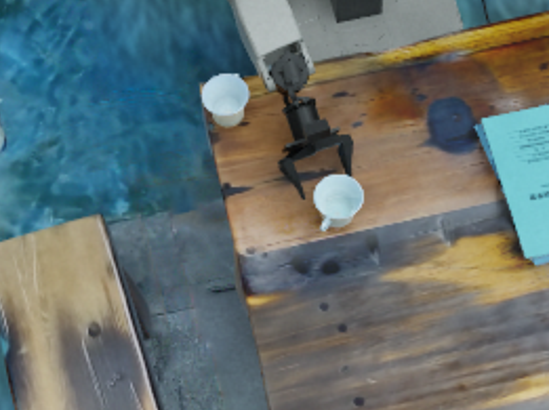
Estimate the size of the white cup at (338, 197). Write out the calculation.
Actual size ≈ 9.1 cm
Edge pixels: (333, 175), (345, 224)
Size in pixels = sqrt((345 - 333)^2 + (224 - 175)^2) = 50 px
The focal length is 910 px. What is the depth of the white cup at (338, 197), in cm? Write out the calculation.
Distance from the camera = focal length * actual size / size in pixels = 910 * 9.1 / 50 = 165.6 cm
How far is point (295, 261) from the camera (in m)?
1.672
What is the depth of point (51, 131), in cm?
259.2
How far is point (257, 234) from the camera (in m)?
1.688
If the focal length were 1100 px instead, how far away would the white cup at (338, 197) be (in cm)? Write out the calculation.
Distance from the camera = focal length * actual size / size in pixels = 1100 * 9.1 / 50 = 200.2 cm
